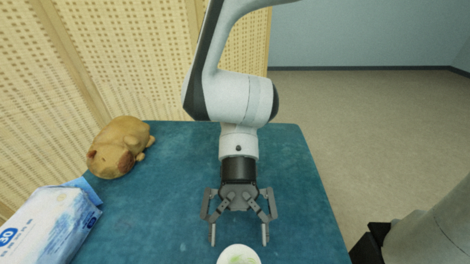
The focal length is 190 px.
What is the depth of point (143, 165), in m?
0.581
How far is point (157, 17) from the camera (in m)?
0.667
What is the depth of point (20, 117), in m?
0.704
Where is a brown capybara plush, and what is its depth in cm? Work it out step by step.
Location: (102, 161)
Endpoints: (101, 130), (134, 162)
Apparent size = sqrt((134 - 101)**2 + (162 - 130)**2) = 46 px
Actual size ~ 12.7 cm
Distance = focal length * actual size / apparent size = 190 * 12.7 / 46 = 52.5 cm
